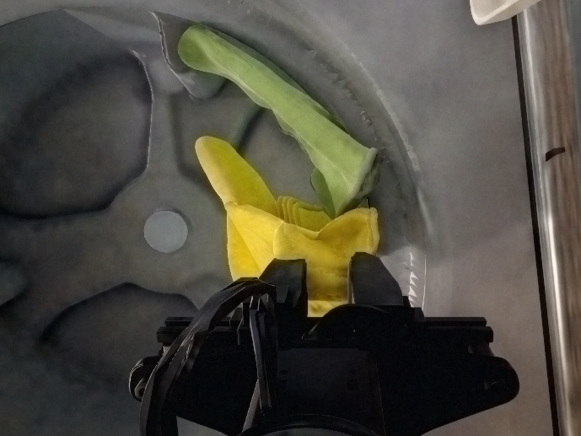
(1) Which one's further back, the green cloth seen at [325, 146] or pixel [228, 385]? Reply in plain English.
Solution: The green cloth seen at [325, 146] lies farther out.
(2) Which one's further back, pixel [125, 402] or pixel [177, 8]? Reply in plain English.
Solution: Pixel [125, 402] lies farther out.
(3) Which one's further back, pixel [523, 333] or pixel [396, 429]? Reply in plain English.
Solution: Pixel [523, 333] lies farther out.
(4) Camera distance of pixel [414, 170], in millimetres? Reply in plain English.
Solution: 189 mm.
(5) What's the straight distance from pixel [523, 333] over to the green cloth seen at [325, 146], in millimetres? Reply in plain English.
Solution: It's about 116 mm.
(6) please estimate depth for pixel [212, 24]
Use millimetres. Reply in plain English.
Solution: I'd say 209 mm.
